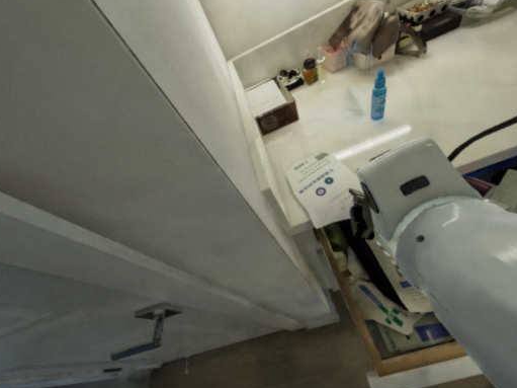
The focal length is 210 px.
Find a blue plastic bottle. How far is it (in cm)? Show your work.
Location: (375, 105)
Endpoints: (377, 120), (379, 81)
Span in pixels = sqrt((379 - 377)^2 + (120 - 81)^2) = 39 px
Physical span ≈ 10.0 cm
Depth = focal length * physical span / span in pixels = 210 * 10.0 / 39 = 53.8 cm
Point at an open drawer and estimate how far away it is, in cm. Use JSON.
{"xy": [460, 367], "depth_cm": 31.7}
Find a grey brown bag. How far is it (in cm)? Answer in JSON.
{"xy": [381, 36], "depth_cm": 59.1}
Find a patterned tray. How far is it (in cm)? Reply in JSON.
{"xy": [431, 13], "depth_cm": 65.6}
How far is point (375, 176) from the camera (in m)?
0.18
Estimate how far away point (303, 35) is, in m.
0.73
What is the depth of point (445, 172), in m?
0.17
